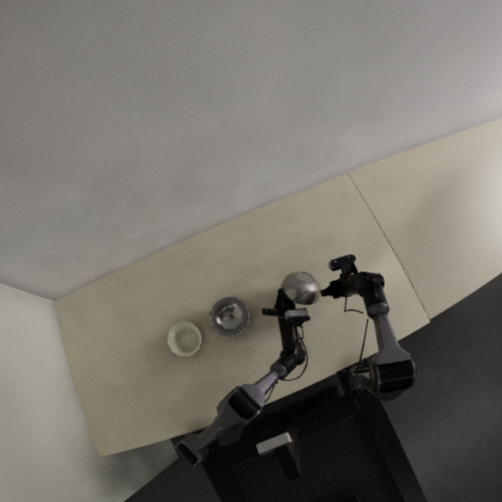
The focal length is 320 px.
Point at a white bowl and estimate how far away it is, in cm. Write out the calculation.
Pixel: (180, 344)
Opposite edges: (184, 321), (184, 357)
Size in the image = 357 − 321 = 36 px
Real size ≈ 12.7 cm
Distance from the camera = focal length × real size / size in the image = 320 × 12.7 / 36 = 112.9 cm
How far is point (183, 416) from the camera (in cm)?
103.2
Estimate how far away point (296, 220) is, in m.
1.26
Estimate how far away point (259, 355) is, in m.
1.10
